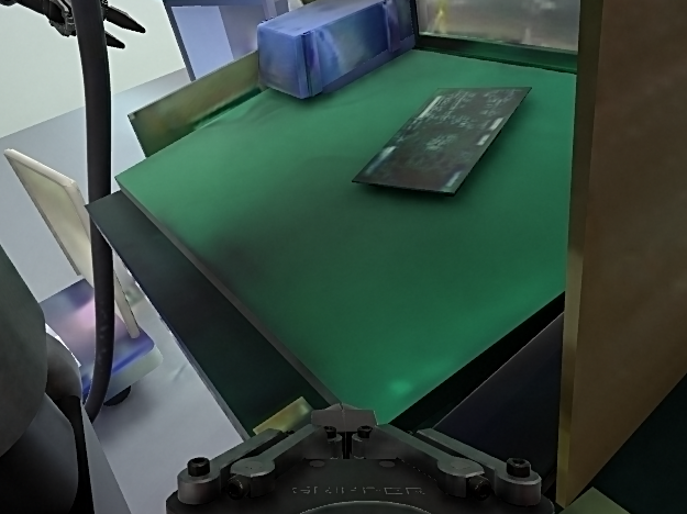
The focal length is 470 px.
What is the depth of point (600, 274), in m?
0.15
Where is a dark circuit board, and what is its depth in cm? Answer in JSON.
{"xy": [454, 142], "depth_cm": 43.2}
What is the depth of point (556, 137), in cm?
41.8
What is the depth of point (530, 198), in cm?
37.0
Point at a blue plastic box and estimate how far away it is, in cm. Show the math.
Location: (358, 15)
Endpoints: (258, 73), (416, 6)
Span in the image = √((416 − 258)² + (73 − 6)²) = 172 px
Actual span ≈ 22.8 cm
Distance = focal length × actual span ÷ span in the image = 470 × 22.8 ÷ 172 = 62.3 cm
